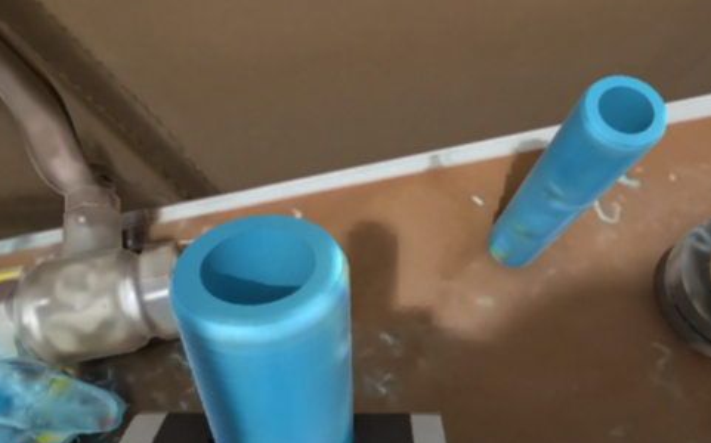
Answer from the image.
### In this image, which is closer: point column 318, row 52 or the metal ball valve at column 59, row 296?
the metal ball valve at column 59, row 296

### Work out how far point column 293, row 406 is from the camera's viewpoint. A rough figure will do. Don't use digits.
six centimetres

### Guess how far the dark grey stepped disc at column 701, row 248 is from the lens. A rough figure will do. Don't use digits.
nineteen centimetres

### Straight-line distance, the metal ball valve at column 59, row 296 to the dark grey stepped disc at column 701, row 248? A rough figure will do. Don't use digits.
twenty-two centimetres

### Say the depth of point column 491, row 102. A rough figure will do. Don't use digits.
thirty centimetres

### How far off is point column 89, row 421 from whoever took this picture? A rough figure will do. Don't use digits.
eighteen centimetres

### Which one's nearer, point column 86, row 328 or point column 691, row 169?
point column 86, row 328

